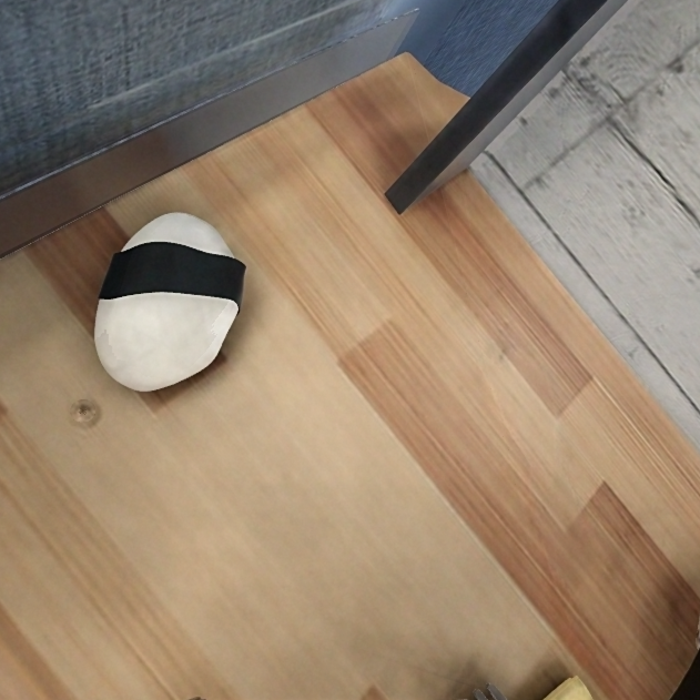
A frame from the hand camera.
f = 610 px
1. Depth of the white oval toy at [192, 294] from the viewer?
Around 17.3 cm
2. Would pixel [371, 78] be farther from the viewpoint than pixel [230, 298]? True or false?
True
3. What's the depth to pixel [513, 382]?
Around 24.3 cm
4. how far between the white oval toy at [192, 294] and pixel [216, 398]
Around 4.1 cm
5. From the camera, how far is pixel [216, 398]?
Around 19.9 cm
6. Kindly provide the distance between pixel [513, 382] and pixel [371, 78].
Around 14.3 cm
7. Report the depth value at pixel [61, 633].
Around 16.5 cm
